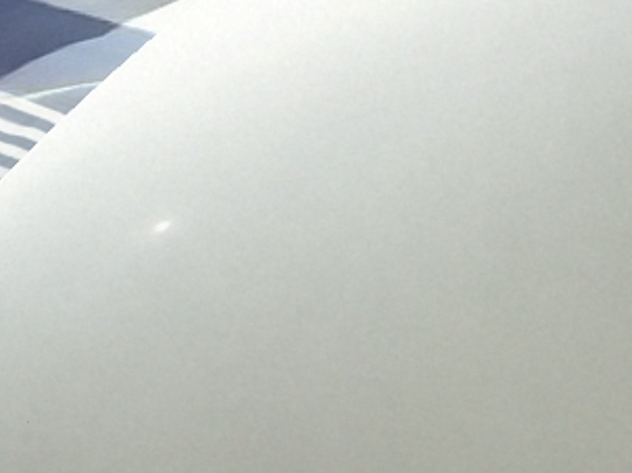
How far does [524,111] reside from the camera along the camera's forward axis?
1.19m

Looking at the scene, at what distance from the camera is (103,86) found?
1.28 metres

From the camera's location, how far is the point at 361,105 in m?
1.19

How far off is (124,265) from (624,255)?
128 mm

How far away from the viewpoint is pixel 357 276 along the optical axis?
3.666 ft

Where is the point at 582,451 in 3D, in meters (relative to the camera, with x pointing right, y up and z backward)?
(0.063, -0.051, -1.055)

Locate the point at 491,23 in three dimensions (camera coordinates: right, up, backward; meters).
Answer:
(0.049, 0.059, -1.233)

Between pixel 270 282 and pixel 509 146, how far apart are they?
88 mm

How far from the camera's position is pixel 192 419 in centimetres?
107.0

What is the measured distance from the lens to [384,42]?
1.23 metres

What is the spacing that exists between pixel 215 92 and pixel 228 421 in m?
0.17

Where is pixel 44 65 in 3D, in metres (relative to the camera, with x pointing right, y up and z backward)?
(-0.086, 0.054, -1.417)

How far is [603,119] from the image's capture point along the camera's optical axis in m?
1.18

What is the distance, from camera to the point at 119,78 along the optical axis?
50.11 inches

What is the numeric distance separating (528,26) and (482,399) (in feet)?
0.61

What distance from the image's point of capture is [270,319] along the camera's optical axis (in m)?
1.10
